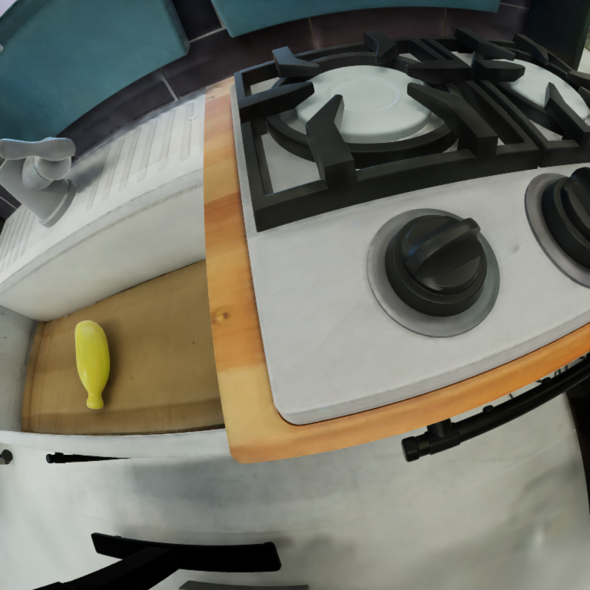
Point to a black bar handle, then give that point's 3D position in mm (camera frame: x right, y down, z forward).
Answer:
[435,442], at (76, 80, 132)

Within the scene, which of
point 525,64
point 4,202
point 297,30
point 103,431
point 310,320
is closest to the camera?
point 310,320

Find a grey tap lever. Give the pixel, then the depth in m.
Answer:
(58, 157), 0.148 m

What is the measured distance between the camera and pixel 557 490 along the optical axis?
0.400 metres

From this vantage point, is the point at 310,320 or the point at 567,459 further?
the point at 567,459

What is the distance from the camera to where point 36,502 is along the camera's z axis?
0.659 metres

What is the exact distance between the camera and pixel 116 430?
19.7 cm

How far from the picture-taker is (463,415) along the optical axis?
54.8 centimetres

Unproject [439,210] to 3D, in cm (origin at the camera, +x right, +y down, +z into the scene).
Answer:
(5.5, -3.3, 10.0)

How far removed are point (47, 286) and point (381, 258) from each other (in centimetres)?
31.8

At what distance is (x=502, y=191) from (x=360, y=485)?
649mm

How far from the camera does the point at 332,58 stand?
0.145 m

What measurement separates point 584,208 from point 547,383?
0.113 metres

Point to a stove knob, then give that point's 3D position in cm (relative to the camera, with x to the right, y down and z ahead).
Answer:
(431,251), at (3.8, -1.2, 7.4)

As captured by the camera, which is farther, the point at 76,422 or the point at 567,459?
the point at 567,459

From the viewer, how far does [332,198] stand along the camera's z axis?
10.7cm

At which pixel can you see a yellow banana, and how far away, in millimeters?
[93, 379], 202 millimeters

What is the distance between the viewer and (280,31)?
0.565ft

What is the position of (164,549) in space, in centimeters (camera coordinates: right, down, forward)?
(-31.0, 60.3, 45.9)

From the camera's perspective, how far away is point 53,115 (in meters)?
0.151

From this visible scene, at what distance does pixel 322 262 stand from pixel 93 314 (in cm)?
29.5
